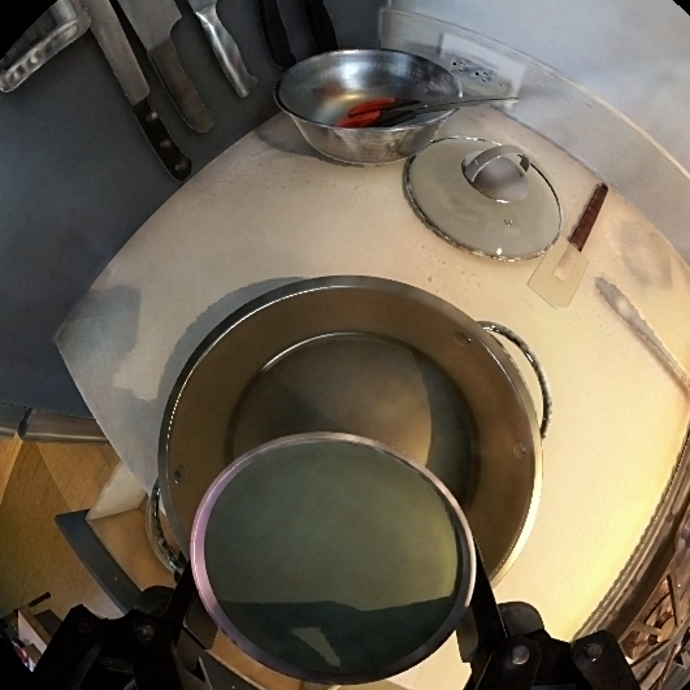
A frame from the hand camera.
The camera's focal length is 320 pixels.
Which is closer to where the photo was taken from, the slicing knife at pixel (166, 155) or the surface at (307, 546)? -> the surface at (307, 546)
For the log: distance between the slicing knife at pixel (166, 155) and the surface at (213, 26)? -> 5 in
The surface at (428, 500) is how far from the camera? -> 3 in
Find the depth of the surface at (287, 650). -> 2 in
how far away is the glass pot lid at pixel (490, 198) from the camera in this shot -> 10 in
